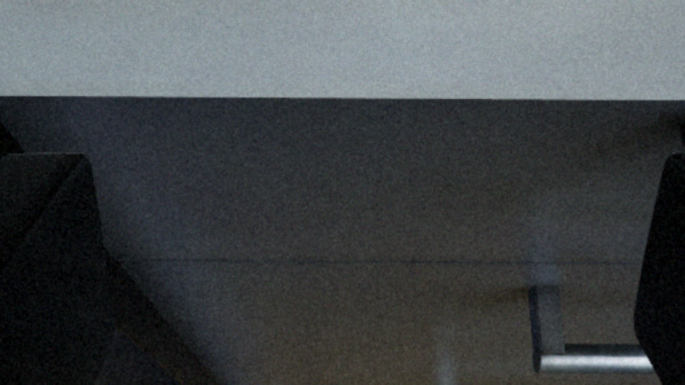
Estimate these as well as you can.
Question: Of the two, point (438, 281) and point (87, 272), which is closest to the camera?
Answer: Point (87, 272).

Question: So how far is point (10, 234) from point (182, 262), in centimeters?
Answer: Around 25.3 cm.

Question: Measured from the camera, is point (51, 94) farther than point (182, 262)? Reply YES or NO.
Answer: NO.

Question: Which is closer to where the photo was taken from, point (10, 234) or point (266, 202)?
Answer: Point (10, 234).

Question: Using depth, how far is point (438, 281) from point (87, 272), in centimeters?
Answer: Around 26.8 cm.

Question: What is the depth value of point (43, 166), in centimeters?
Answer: Around 6.8 cm.

